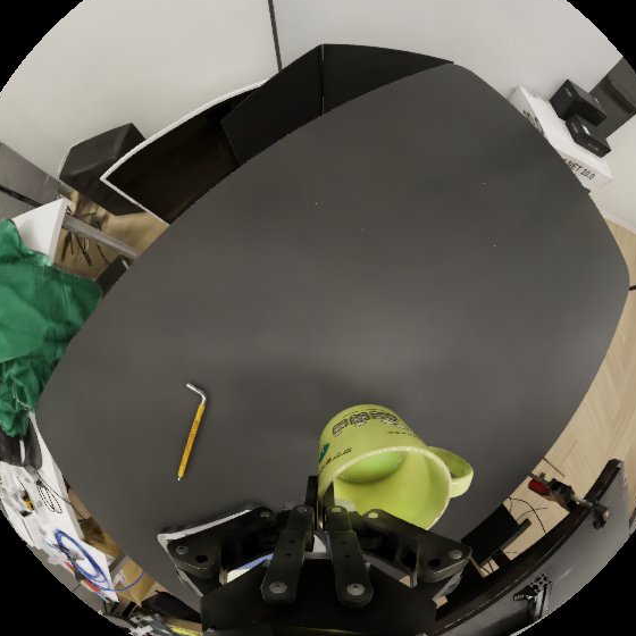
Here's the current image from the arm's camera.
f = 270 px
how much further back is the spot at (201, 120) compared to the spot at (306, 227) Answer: Approx. 273 mm.
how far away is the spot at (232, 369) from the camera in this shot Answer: Approx. 322 mm.
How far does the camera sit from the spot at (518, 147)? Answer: Approx. 335 mm.
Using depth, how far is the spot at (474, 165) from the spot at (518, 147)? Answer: Approx. 156 mm.
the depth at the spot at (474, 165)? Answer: Approx. 333 mm.
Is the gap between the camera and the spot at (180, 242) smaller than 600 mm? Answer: Yep.
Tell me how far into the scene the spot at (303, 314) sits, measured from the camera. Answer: Approx. 324 mm.
